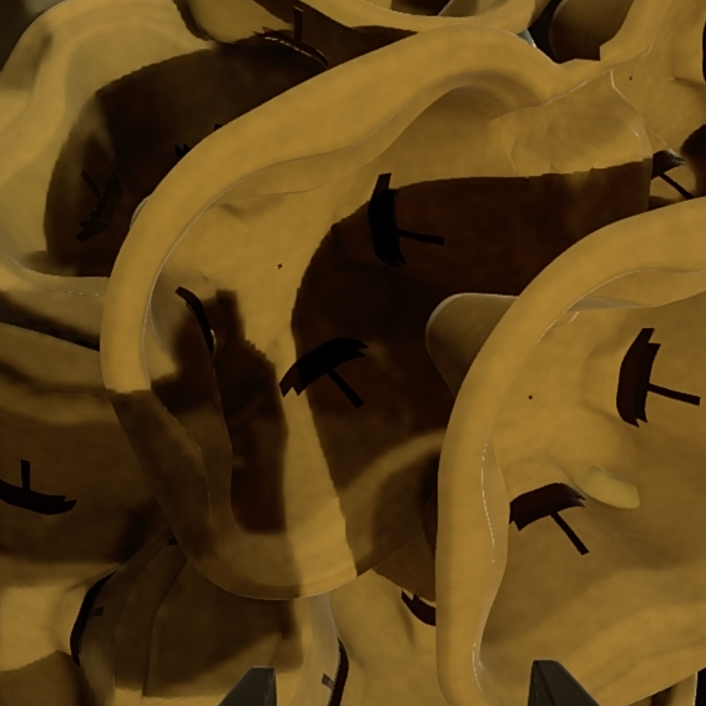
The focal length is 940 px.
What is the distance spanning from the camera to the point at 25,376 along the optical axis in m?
0.218

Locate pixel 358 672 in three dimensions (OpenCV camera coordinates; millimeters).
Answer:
(1, 82, 239)

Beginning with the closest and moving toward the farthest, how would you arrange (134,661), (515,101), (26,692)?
1. (515,101)
2. (134,661)
3. (26,692)

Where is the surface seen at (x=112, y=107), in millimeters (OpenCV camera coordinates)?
(-71, -73, 286)

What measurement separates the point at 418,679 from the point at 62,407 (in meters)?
0.115

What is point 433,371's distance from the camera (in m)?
0.231

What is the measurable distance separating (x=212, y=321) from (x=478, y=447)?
0.080m

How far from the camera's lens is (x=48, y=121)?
25.2cm

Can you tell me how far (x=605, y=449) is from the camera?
0.755ft

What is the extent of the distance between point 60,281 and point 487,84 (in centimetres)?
11.7

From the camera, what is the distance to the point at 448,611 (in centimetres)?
15.6

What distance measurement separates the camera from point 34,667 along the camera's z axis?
0.762 feet

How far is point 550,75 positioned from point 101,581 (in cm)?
16.0

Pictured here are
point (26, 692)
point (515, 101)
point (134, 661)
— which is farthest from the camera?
point (26, 692)

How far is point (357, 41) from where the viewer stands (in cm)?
22.7

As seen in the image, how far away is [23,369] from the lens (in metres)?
0.217

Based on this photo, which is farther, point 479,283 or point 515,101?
point 479,283

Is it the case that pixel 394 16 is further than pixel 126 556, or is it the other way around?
pixel 126 556

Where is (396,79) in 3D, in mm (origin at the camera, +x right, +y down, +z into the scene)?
(7, -44, 156)

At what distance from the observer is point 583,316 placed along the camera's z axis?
0.210 m

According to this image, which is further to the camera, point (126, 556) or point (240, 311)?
point (126, 556)

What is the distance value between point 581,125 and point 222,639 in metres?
0.132

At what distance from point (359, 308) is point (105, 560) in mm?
93
